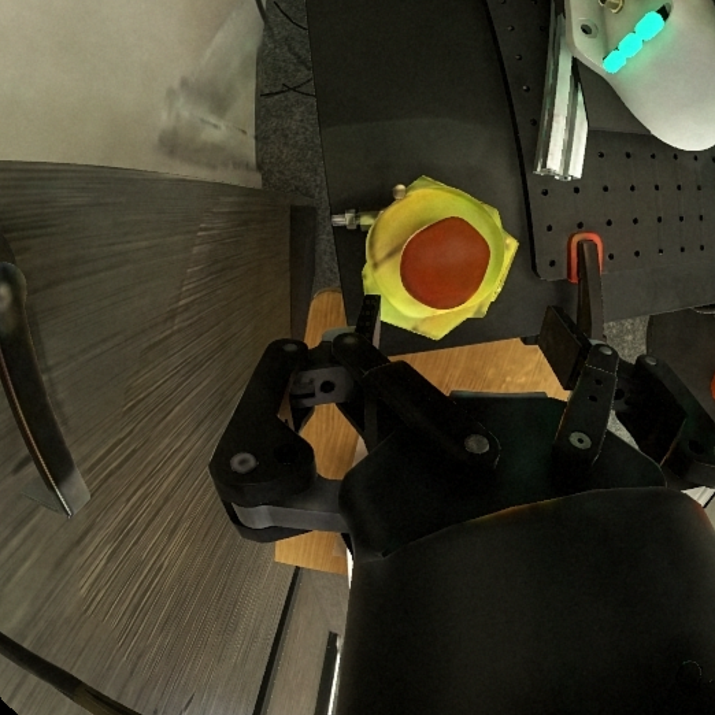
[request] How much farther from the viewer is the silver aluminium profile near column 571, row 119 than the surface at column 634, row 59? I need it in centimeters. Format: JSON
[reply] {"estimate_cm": 5.8}
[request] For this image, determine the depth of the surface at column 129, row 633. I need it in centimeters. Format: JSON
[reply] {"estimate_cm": 25.5}
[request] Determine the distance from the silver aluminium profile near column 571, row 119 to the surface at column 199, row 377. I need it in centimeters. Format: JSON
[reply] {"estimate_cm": 47.0}
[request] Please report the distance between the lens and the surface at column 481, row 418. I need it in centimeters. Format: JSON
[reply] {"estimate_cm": 9.0}
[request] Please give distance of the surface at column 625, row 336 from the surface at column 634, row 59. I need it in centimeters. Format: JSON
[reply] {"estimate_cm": 114.6}
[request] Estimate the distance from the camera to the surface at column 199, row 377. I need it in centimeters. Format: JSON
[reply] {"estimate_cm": 44.4}
